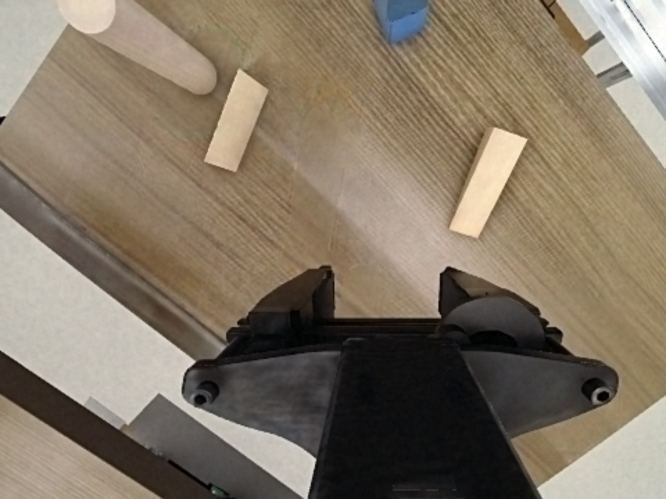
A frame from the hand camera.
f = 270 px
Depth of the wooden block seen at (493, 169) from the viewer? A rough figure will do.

Close to 21 cm.

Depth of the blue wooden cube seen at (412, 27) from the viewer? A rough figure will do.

Close to 20 cm.

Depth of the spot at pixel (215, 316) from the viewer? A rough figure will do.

Close to 29 cm.

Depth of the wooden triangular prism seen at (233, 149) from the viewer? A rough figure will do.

Close to 24 cm.

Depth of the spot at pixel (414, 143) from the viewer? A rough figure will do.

Close to 23 cm.

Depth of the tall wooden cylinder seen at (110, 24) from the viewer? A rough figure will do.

Close to 16 cm.

